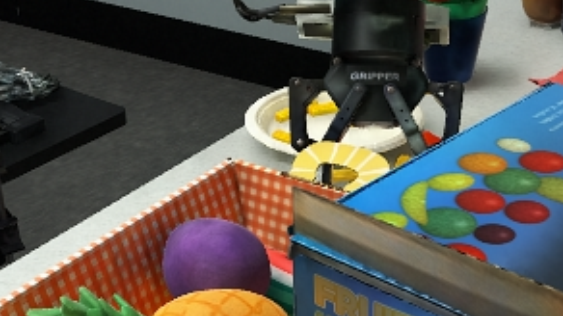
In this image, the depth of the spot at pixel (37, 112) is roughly 59.1 inches.
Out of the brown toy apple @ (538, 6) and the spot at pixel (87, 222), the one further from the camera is the brown toy apple @ (538, 6).
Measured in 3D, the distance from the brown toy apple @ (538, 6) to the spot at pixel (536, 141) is 27.9 inches.
